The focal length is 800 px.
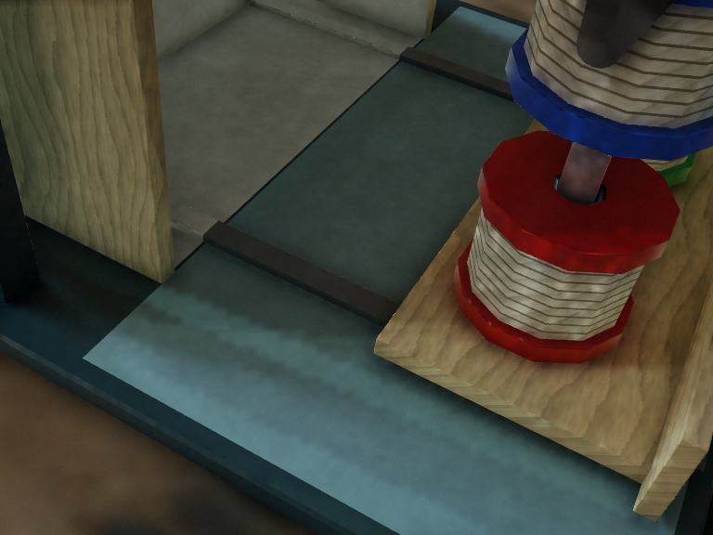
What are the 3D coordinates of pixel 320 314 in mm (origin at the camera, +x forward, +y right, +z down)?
(218, -10, 13)

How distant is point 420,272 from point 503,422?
2.11 inches

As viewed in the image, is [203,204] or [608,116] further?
[203,204]

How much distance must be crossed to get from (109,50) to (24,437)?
0.093 m

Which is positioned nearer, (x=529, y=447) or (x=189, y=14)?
(x=529, y=447)

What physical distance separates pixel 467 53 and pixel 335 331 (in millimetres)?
162

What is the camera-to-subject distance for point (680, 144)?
15.6 centimetres

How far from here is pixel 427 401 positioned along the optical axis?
20.1 centimetres

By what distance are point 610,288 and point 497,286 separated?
2.7 cm

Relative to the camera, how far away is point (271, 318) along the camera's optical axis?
0.215 m

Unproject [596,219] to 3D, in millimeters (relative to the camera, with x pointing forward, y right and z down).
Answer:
(184, 55, -11)

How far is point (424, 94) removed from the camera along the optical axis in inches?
11.89

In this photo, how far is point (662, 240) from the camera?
0.181 m

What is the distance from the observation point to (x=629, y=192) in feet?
0.630

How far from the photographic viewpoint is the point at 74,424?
0.196 meters

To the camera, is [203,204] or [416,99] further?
[416,99]

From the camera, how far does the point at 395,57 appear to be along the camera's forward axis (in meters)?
0.318

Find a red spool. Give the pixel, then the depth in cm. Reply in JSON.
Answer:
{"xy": [548, 280], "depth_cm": 18.6}
